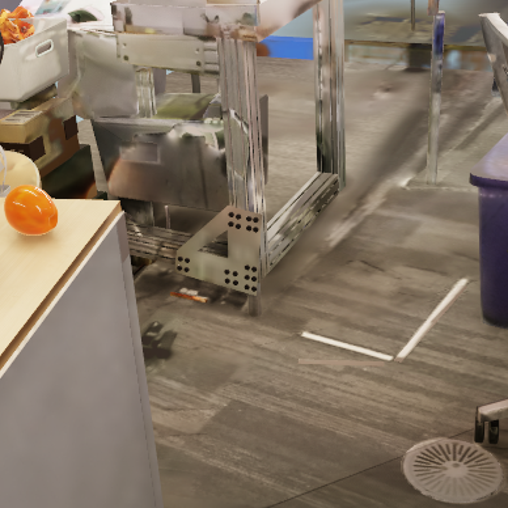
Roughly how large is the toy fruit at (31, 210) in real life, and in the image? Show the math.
Actual size ≈ 8.3 cm
Endpoints: (4, 210), (57, 210)
Apparent size = 57 − 4 = 53 px
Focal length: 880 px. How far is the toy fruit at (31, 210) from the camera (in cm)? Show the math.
Distance = focal length × actual size / apparent size = 880 × 8.3 / 53 = 137.8 cm
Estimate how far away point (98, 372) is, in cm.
141.8
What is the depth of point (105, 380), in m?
1.448
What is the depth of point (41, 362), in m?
1.209
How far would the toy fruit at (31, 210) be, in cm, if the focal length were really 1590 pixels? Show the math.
Distance = focal length × actual size / apparent size = 1590 × 8.3 / 53 = 249.0 cm
